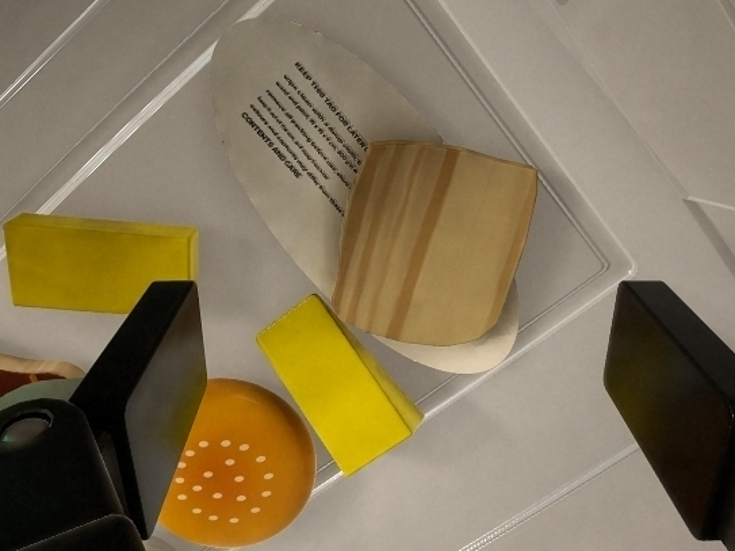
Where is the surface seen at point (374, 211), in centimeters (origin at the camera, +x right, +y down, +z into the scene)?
(0.2, -2.1, 21.0)

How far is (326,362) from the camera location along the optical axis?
23.0 cm

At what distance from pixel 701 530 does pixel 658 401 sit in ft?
0.059

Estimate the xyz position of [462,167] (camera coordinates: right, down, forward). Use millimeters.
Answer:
(30, -34, 205)

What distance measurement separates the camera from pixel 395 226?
0.212 metres

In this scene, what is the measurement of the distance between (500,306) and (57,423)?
6.82 inches

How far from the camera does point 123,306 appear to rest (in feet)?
0.716

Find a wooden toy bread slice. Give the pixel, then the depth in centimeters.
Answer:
(398, 257), 21.6 centimeters

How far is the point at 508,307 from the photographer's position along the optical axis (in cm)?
23.3

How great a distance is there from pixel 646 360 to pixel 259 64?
149 mm

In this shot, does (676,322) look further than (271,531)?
No

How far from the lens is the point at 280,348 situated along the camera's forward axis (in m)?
0.234

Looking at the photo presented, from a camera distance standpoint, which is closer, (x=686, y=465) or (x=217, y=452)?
(x=686, y=465)

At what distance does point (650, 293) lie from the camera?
105 mm

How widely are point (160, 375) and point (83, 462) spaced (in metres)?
0.027

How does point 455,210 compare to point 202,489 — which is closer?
point 455,210

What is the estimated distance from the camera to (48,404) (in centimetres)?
7.2

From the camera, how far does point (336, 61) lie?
201mm
